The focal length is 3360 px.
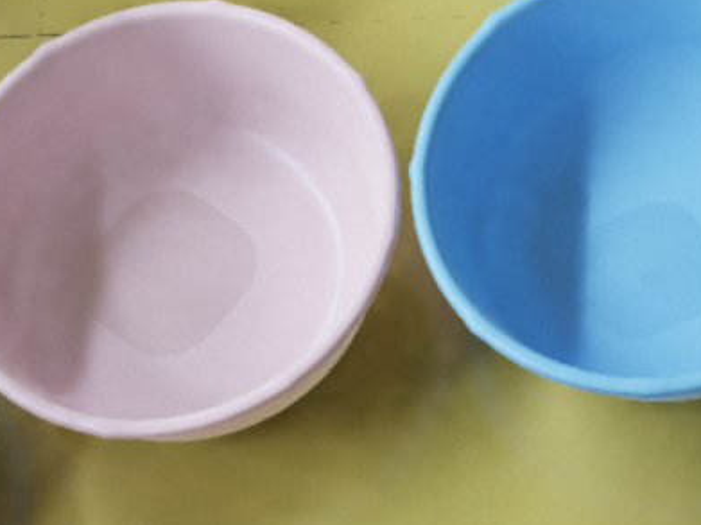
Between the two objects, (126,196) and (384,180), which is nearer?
(384,180)

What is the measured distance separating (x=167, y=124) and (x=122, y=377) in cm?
20.5

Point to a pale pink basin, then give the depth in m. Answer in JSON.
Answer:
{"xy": [115, 294], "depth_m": 2.531}

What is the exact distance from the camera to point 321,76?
2461mm

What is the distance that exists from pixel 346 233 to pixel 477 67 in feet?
0.567

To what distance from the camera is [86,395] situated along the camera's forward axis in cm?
249.2

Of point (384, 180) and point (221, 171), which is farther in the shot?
point (221, 171)

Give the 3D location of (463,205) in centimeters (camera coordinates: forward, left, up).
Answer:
(244.5, -8.2, 4.2)

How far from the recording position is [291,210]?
8.309 feet

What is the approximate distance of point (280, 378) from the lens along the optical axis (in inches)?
91.93

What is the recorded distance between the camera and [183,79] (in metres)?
2.543

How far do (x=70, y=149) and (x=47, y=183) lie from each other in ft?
0.103

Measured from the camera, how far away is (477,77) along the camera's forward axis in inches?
95.83

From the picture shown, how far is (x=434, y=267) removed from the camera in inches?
92.57

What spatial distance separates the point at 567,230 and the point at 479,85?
0.429 feet

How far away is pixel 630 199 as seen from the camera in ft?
8.139

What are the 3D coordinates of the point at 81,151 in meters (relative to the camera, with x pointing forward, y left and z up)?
(2.562, 0.205, 0.085)
